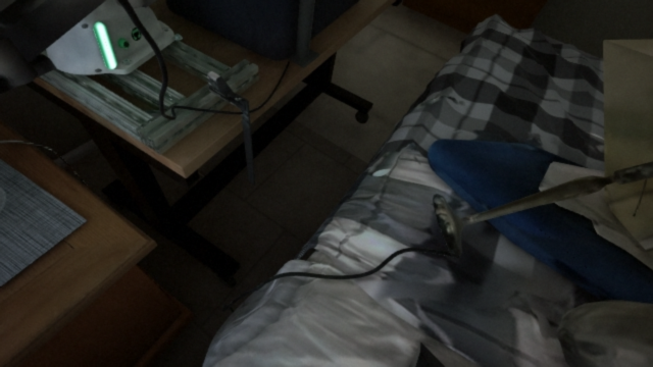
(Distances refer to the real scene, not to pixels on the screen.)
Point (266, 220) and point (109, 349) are 67.3 cm apart.
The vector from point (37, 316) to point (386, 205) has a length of 59.1 cm.
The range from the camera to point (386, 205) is 61.4 cm.
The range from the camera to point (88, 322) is 57.7 cm.
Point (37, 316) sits 45.1 cm from the camera.
